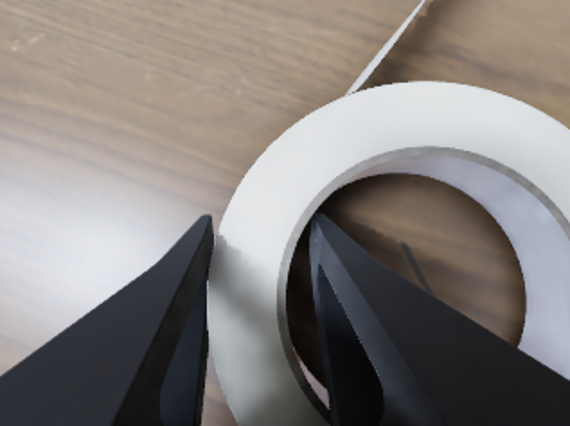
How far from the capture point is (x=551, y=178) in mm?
110

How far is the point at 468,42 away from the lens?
0.14 metres

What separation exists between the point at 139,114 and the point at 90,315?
0.317ft

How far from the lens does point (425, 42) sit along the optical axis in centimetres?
14.4

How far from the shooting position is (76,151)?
0.450ft

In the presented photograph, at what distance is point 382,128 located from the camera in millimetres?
109

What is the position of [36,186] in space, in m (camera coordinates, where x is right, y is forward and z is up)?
(-0.089, 0.136, 0.010)

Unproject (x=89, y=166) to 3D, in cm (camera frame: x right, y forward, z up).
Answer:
(-7.1, 13.7, 1.7)

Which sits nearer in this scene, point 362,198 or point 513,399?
point 513,399

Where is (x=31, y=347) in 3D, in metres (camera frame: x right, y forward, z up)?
(-0.087, 0.130, -0.045)

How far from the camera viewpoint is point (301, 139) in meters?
0.11

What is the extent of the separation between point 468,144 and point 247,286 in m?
0.07

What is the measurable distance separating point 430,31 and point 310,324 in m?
0.11

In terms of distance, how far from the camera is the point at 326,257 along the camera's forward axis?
95 millimetres

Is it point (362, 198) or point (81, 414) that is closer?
point (81, 414)

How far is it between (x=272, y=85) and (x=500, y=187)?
0.08 m

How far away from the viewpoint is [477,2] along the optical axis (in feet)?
0.48

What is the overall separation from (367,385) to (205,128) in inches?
3.74

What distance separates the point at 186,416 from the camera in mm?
89

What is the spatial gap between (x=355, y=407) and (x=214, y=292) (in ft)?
0.14
